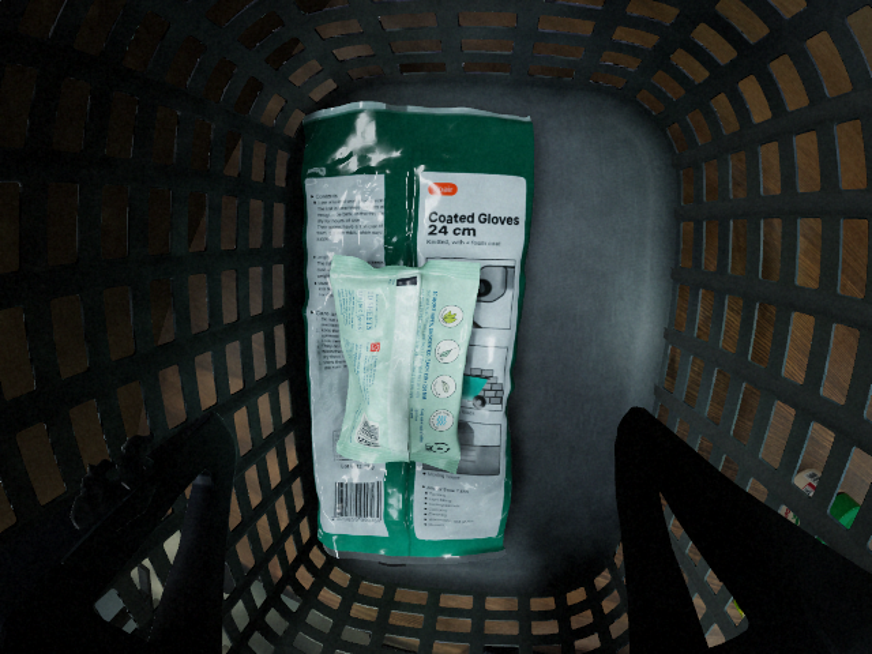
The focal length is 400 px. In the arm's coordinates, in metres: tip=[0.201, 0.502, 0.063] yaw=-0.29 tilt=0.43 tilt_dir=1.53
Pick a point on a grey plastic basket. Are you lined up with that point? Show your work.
Grey plastic basket: pixel (578, 266)
Spot straight below the gripper: (453, 330)
Offset right in the picture ≈ 0.073 m
Offset up in the picture ≈ 0.034 m
Picture right, in the arm's axes = (cos(yaw), sin(yaw)) = (cos(-0.29), sin(-0.29)) = (0.958, -0.286)
Picture up, in the arm's axes = (-sin(yaw), cos(yaw)) = (0.286, 0.958)
Move = offset right × picture right + offset up × picture up = 0.073 × (0.958, -0.286) + 0.034 × (0.286, 0.958) = (0.080, 0.012) m
New position = tip + move = (0.201, 0.502) + (0.080, 0.012) = (0.281, 0.514) m
Length of the move = √(0.080² + 0.012²) = 0.081 m
Lined up (within 0.02 m)? 0.081 ≥ 0.02, so no
